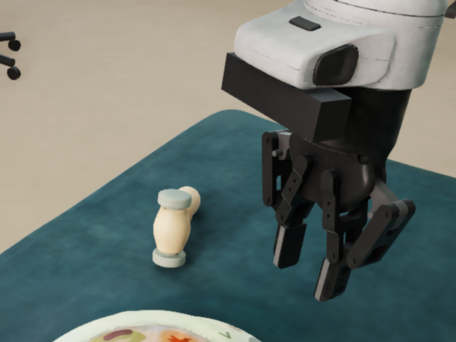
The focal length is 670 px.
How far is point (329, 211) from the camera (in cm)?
46.9
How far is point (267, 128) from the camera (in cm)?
96.0
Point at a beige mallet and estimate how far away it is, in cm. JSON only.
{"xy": [174, 217], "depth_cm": 65.3}
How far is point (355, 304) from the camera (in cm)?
64.2
